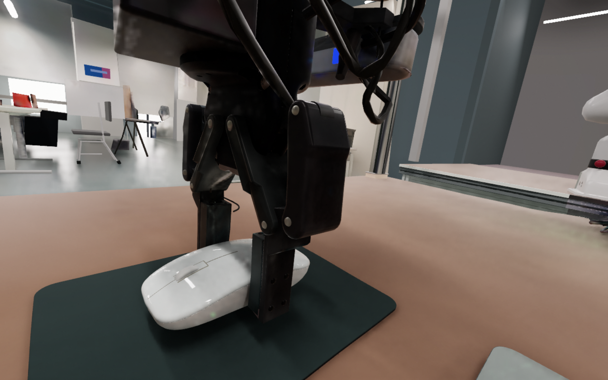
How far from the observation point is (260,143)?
13.6cm

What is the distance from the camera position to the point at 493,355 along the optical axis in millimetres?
153

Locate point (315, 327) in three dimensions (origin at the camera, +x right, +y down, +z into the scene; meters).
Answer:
(0.007, 0.091, 0.175)

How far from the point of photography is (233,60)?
122 millimetres

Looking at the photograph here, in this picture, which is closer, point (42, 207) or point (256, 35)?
point (256, 35)

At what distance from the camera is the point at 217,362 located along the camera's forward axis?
141 millimetres

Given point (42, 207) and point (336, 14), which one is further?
point (42, 207)

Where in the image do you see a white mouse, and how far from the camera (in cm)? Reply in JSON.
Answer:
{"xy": [197, 279], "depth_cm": 15.2}

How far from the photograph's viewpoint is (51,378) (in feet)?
0.41

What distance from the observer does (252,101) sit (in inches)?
5.38

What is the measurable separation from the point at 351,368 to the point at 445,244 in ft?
0.86

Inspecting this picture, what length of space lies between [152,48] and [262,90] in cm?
5.6

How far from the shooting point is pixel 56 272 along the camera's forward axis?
0.20 meters

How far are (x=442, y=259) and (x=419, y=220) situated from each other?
151 millimetres

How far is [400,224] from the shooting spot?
41.7 cm

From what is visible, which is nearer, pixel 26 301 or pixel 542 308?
pixel 26 301

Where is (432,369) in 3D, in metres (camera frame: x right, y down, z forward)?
(0.076, 0.106, 0.155)

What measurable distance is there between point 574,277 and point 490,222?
0.20m
